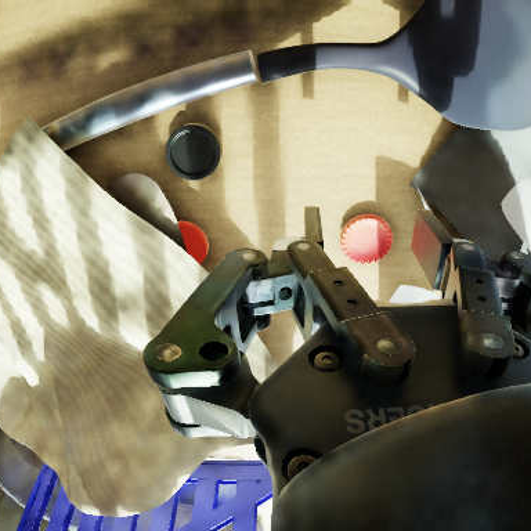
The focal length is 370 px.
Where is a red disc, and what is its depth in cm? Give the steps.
Pixel: (374, 242)
Edges: (340, 239), (392, 239)
Size in pixels = 392 - 340 = 52 px
Real size ≈ 3.2 cm
Distance from the camera = focal length × real size / size in pixels = 370 × 3.2 / 52 = 22.8 cm
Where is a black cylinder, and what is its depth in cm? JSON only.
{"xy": [183, 148], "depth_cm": 18.6}
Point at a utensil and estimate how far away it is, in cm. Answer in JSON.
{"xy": [510, 76], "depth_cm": 15.8}
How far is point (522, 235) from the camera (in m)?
0.21
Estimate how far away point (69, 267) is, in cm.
18.9
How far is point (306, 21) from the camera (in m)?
0.16
